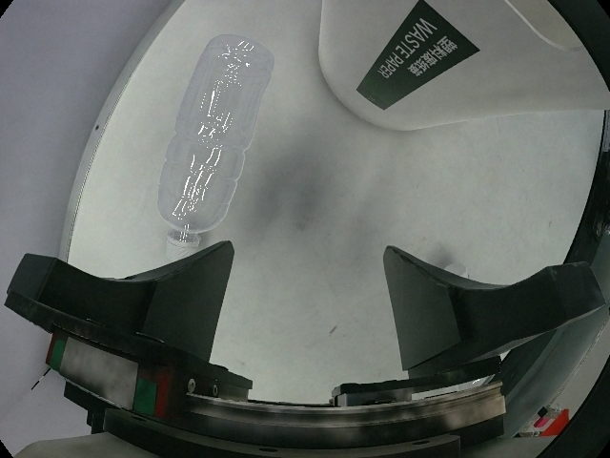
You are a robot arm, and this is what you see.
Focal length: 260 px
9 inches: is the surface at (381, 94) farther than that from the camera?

No.

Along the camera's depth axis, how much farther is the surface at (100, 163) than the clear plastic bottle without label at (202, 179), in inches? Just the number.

1.8

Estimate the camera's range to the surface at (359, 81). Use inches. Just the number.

6.1

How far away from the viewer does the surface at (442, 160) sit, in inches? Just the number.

9.7

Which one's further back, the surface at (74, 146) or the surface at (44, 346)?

surface at (44, 346)

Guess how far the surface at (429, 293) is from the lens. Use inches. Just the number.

3.4

